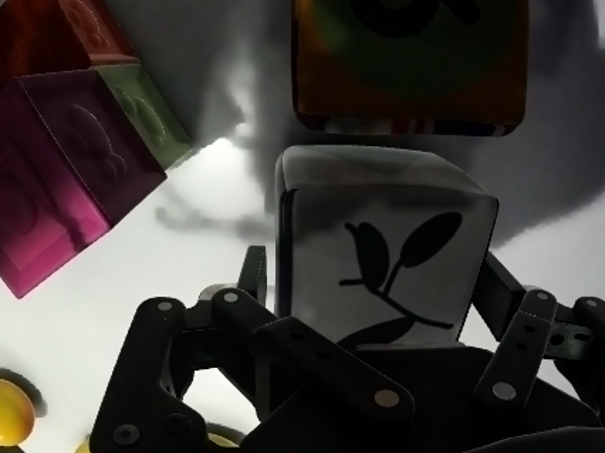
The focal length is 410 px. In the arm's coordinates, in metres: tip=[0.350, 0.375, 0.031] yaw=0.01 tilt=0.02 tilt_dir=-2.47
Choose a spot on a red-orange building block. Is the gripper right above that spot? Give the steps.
Red-orange building block: at (73, 10)
Spot straight below the gripper: (355, 216)
Offset right in the image ≈ -0.133 m
Offset up in the image ≈ 0.107 m
Image right, in the arm's axes = (cos(yaw), sin(yaw)) = (cos(0.01), sin(0.01)) = (1.000, 0.010)
Image up, in the arm's axes = (-sin(yaw), cos(yaw)) = (-0.010, 1.000)
Move = offset right × image right + offset up × image up = -0.133 × (1.000, 0.010) + 0.107 × (-0.010, 1.000) = (-0.134, 0.106) m
Target = tip + move = (0.350, 0.375) + (-0.134, 0.106) = (0.216, 0.481) m
Distance to move = √((-0.134)² + 0.106²) = 0.171 m
Lined up (within 0.02 m)? 0.171 ≥ 0.02, so no
